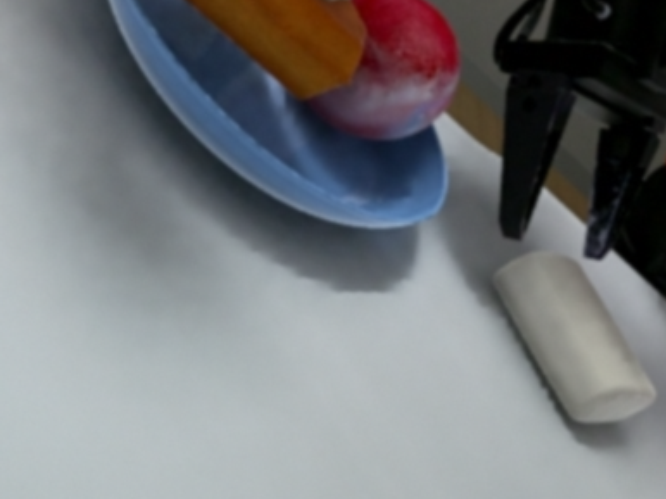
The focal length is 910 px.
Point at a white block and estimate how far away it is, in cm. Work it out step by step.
Pixel: (556, 304)
Opposite edges: (525, 254), (621, 419)
Span in the image = sqrt((621 - 525)^2 + (419 - 254)^2) = 191 px
Real span ≈ 9.1 cm
Distance from the camera = focal length * real span / span in the image = 910 * 9.1 / 191 = 43.4 cm
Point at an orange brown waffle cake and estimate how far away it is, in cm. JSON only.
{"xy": [323, 42], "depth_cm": 35.4}
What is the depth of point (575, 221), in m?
0.623
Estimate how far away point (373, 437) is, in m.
0.322
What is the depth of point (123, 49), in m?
0.368
